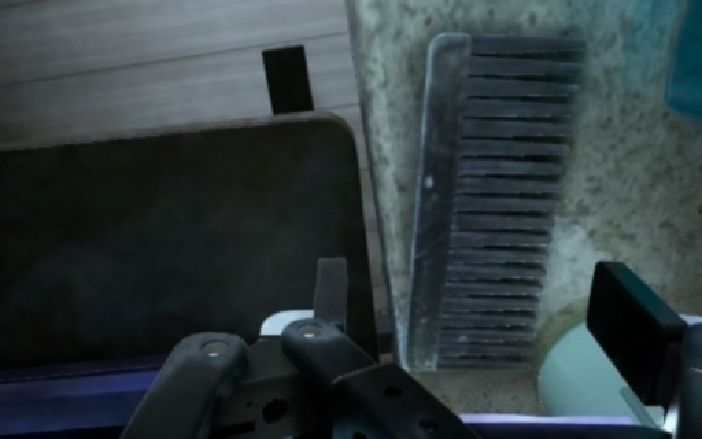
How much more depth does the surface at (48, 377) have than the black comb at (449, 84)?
17.0 cm
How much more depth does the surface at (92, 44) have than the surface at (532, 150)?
77.4 cm
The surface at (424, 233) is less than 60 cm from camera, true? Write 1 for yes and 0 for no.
1
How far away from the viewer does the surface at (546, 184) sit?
23.9 cm
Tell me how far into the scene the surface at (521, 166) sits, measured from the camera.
23.6 cm
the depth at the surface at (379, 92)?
22.9 cm
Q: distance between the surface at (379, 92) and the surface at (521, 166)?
6.6 cm
